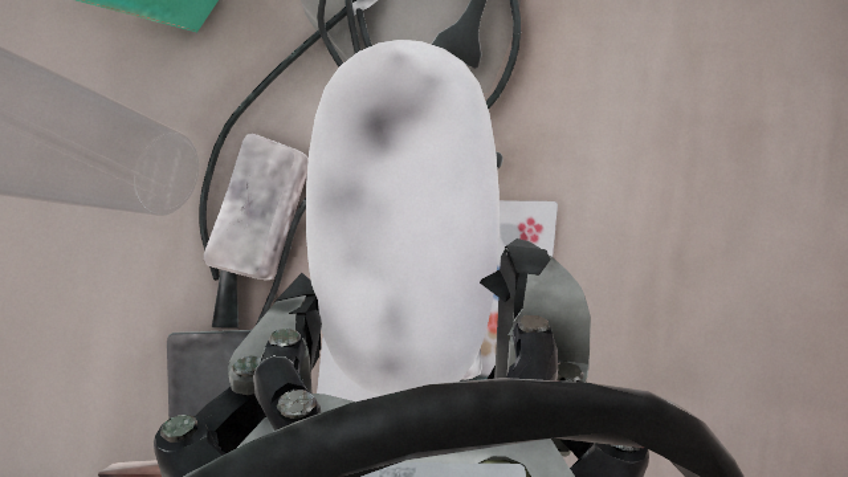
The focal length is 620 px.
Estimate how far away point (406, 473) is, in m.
0.12
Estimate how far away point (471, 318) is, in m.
0.18
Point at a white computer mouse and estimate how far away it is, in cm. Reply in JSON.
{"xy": [395, 210], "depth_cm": 17.5}
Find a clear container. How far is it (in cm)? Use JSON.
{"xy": [102, 153], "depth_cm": 37.6}
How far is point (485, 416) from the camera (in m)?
0.06
